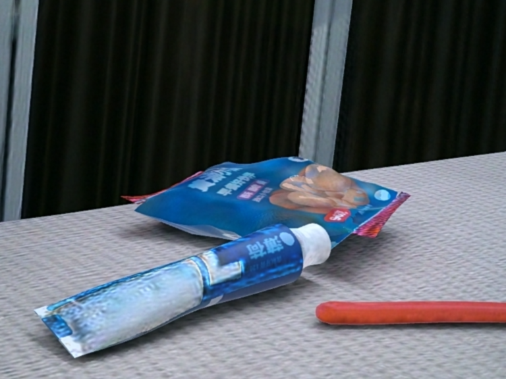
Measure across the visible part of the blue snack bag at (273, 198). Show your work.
Real span ~ 16.4 cm
Edges: (164, 189), (395, 210)
Span in pixels = sqrt((395 - 164)**2 + (210 - 189)**2) = 232 px
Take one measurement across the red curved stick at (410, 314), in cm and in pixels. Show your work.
Real span ~ 1.3 cm
Edges: (410, 301), (410, 323)
Span in pixels = 323 - 301 = 22 px
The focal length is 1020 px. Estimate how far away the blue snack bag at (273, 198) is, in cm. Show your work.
Depth = focal length * real span / span in pixels = 1020 * 16.4 / 232 = 72.1 cm
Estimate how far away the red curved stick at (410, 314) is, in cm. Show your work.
Depth = focal length * real span / span in pixels = 1020 * 1.3 / 22 = 60.3 cm
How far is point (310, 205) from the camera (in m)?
0.70
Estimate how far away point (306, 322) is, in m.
0.60
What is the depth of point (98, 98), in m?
1.17
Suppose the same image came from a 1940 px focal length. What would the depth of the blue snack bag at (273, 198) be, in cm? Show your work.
Depth = focal length * real span / span in pixels = 1940 * 16.4 / 232 = 137.1 cm
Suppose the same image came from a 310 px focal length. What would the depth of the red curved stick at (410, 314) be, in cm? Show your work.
Depth = focal length * real span / span in pixels = 310 * 1.3 / 22 = 18.3 cm
